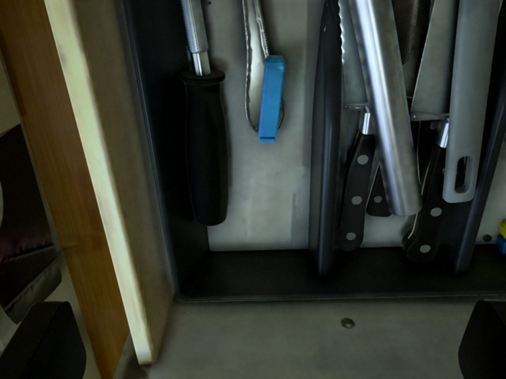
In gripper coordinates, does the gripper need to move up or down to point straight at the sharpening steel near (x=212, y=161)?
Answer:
Down.
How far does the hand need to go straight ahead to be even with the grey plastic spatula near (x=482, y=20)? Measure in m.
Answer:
0.160 m.
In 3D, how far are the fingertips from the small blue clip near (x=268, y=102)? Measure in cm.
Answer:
17.6 cm.
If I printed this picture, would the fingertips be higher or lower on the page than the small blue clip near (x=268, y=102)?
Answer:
Lower.
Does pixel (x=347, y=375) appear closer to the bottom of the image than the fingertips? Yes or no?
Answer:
Yes.
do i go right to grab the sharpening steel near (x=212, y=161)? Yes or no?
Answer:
No.
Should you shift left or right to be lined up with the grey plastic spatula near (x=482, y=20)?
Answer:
Right.
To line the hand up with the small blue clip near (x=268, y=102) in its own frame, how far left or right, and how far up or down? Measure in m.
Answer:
0.005 m right, 0.014 m down.
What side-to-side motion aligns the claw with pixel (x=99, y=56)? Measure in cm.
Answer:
7.6 cm left.
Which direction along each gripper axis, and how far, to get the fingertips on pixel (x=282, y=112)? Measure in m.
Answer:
0.015 m right, 0.024 m down, 0.187 m forward.
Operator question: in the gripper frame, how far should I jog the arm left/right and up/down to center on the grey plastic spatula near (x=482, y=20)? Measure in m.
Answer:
0.119 m right, 0.037 m up.
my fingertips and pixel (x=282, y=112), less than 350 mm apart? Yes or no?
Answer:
Yes.
